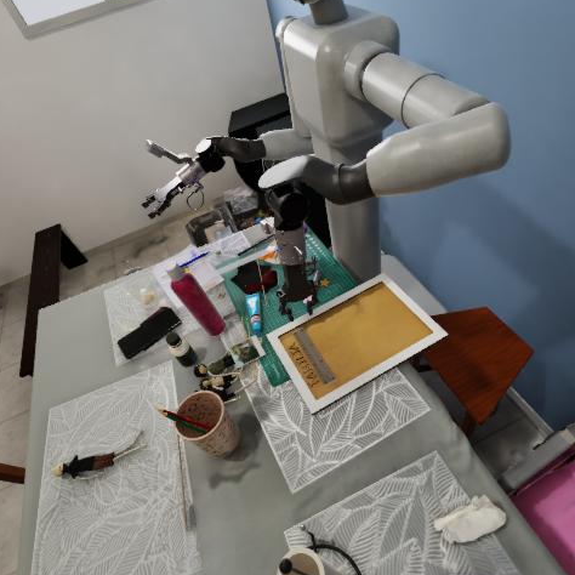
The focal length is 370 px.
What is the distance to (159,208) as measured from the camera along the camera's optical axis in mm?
1165

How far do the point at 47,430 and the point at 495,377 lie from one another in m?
1.163

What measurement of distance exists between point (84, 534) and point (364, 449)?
1.773 feet

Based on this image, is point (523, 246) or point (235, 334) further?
point (523, 246)

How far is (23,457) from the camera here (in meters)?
1.713

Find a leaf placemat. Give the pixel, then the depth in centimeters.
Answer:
[123,556], 62.7 centimeters

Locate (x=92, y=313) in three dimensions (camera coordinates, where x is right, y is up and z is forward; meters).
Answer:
(-0.555, -0.079, 1.084)

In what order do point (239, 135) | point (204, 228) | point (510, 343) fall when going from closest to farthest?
point (510, 343)
point (239, 135)
point (204, 228)

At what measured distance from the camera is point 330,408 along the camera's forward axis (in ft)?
2.393

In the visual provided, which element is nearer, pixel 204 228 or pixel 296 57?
pixel 296 57

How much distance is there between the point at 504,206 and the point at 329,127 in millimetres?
593

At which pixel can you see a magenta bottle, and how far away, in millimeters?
(188, 286), 793 millimeters

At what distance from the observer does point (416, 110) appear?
603mm

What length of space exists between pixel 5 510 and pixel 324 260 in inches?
68.37

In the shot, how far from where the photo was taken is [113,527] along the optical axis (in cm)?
66.5

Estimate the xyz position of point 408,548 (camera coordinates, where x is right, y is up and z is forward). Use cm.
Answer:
(19.0, -41.0, 54.2)

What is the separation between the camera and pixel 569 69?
2.552 feet

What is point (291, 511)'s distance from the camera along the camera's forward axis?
617 mm

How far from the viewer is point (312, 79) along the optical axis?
0.856 m

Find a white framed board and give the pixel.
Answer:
(365, 330)
